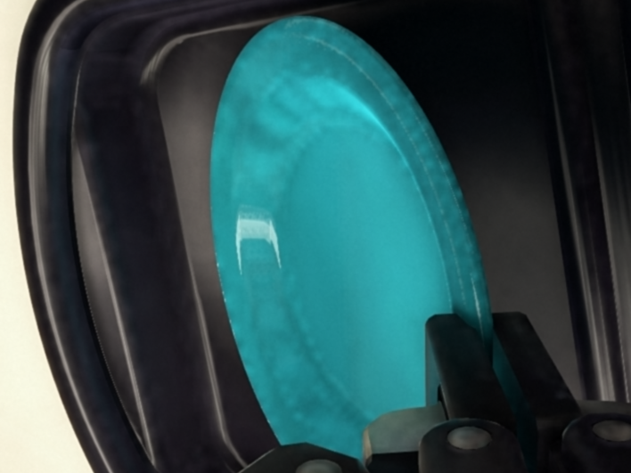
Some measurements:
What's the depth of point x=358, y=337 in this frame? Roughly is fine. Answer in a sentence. Relative to the camera, point x=358, y=337 sits at a depth of 8 in.
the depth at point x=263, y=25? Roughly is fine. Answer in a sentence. Looking through the camera, point x=263, y=25 is about 9 in away.
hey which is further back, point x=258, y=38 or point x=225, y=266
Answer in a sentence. Comparing point x=225, y=266 and point x=258, y=38, the more distant object is point x=225, y=266.
